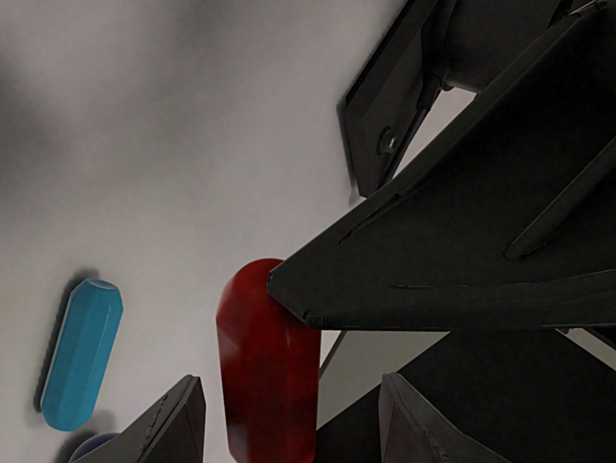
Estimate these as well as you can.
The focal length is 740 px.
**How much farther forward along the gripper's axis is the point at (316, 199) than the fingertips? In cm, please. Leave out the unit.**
21.4

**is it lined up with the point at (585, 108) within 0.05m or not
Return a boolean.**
false

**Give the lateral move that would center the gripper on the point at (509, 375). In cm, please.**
right 5.1

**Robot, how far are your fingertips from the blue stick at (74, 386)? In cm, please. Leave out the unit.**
12.5

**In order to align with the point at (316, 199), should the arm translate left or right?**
right

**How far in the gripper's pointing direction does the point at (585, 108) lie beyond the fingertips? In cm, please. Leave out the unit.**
3.3

